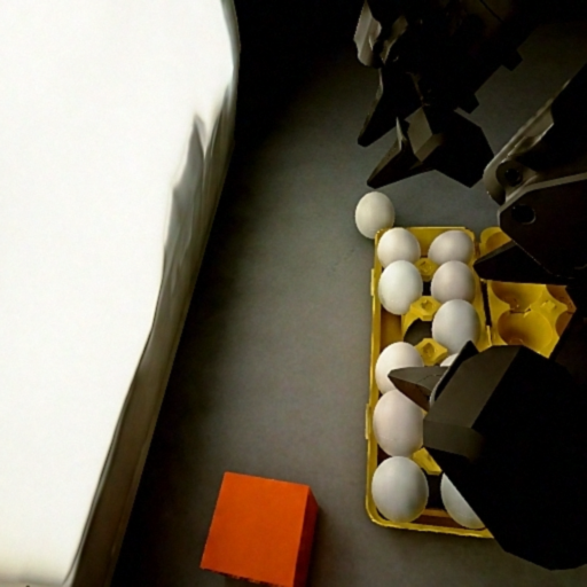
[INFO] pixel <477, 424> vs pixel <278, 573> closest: Pixel <477, 424>
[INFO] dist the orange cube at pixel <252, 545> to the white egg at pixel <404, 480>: 11 cm
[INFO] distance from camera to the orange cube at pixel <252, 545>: 29 cm
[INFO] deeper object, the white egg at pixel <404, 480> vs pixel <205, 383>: Pixel <205, 383>
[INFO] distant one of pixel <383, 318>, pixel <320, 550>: Pixel <383, 318>
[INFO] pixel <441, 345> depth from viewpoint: 39 cm
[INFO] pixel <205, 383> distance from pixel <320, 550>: 17 cm
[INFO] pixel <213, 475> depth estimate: 38 cm
